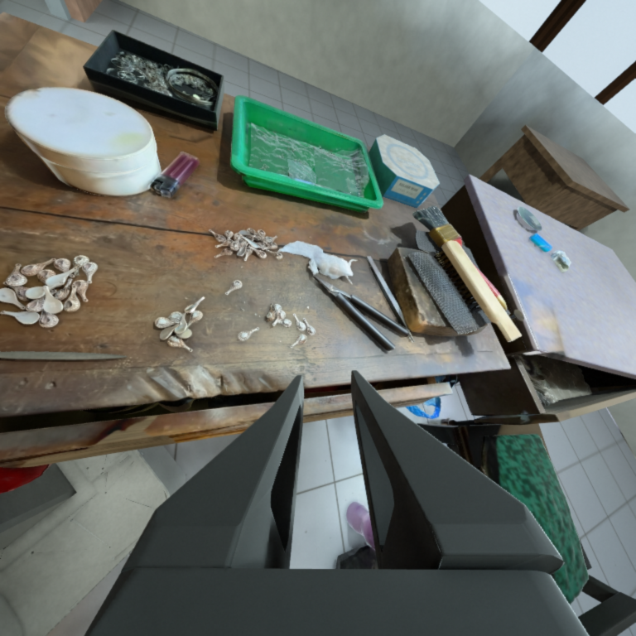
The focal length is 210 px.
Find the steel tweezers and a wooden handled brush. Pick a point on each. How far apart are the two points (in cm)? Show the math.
Steel tweezers: pixel (387, 294), depth ≈ 29.9 cm
Wooden handled brush: pixel (490, 305), depth ≈ 27.8 cm
Offset across the image ≈ 13.3 cm
Depth offset = 29.9 - 27.8 = 2.1 cm
Total distance = √(offset across the image² + depth offset²) = √(13.3² + 2.1²) = 13.5 cm
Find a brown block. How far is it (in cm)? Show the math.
Location: (410, 291)
Opposite edges: (389, 257), (455, 335)
Apparent size = √((455 - 389)² + (335 - 257)²) = 102 px
Real size ≈ 15.0 cm
Depth = focal length × real size / apparent size = 210 × 15.0 / 102 = 30.9 cm
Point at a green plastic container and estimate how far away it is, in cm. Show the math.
Location: (241, 118)
Opposite edges: (232, 135), (380, 192)
Apparent size = √((380 - 232)² + (192 - 135)²) = 159 px
Real size ≈ 23.7 cm
Depth = focal length × real size / apparent size = 210 × 23.7 / 159 = 31.3 cm
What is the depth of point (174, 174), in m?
0.254
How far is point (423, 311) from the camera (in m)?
0.271
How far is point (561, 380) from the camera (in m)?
0.575
